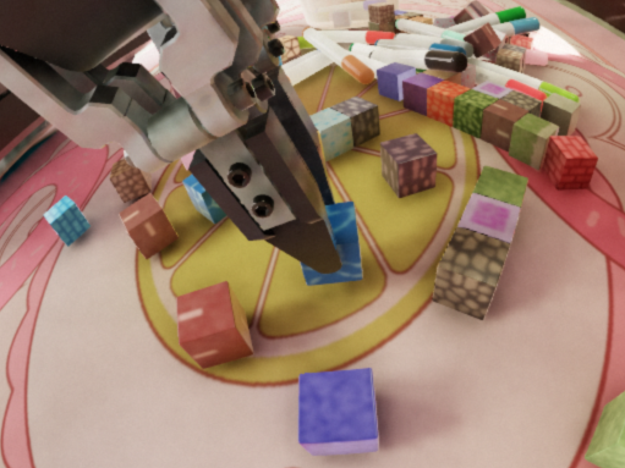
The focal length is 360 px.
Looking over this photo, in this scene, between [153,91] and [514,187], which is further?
[514,187]

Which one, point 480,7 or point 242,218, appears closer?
point 242,218

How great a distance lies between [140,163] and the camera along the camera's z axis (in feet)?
0.201

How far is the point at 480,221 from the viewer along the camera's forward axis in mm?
117

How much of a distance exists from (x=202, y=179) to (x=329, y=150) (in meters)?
0.121

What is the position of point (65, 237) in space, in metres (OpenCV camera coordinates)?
(-0.147, 0.002, 0.181)

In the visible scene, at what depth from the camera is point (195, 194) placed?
166 mm

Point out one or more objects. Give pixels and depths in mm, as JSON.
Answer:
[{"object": "pale edged green block", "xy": [532, 153], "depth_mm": 158}, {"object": "bright blue marbled block", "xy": [341, 231], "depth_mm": 114}, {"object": "brown block", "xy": [153, 221], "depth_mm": 156}, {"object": "red block", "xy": [219, 331], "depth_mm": 106}, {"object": "pale blue block", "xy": [334, 141], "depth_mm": 188}]

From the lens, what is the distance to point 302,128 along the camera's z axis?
0.339 ft

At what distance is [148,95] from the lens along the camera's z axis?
0.063 meters

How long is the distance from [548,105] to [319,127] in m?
0.136

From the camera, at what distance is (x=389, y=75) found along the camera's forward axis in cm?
22.3

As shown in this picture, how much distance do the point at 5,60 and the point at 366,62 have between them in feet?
0.868

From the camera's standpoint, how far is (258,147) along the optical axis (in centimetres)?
7.3

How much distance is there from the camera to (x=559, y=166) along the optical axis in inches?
5.63

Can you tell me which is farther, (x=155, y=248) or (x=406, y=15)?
(x=406, y=15)

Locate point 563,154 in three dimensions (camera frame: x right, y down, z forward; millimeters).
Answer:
(117, -37, 138)

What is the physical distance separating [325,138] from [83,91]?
138 millimetres
